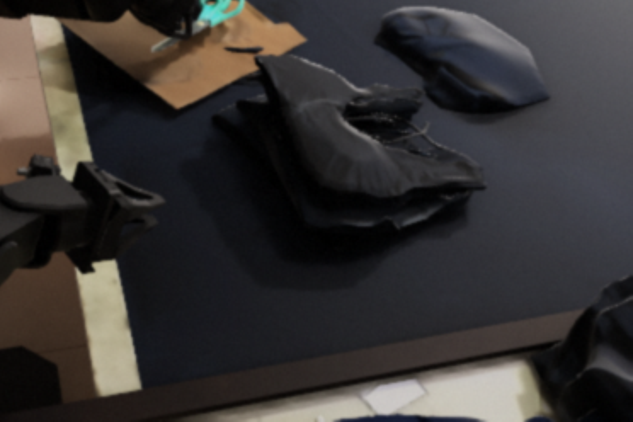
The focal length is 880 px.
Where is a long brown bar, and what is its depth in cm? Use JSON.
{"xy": [273, 383], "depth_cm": 92.5}
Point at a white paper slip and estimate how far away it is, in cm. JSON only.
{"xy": [387, 399], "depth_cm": 92.6}
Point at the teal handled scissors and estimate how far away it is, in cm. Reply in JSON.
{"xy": [208, 16], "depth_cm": 141.5}
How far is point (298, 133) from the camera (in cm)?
112.1
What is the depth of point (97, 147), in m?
1.242
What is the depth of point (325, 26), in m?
1.526
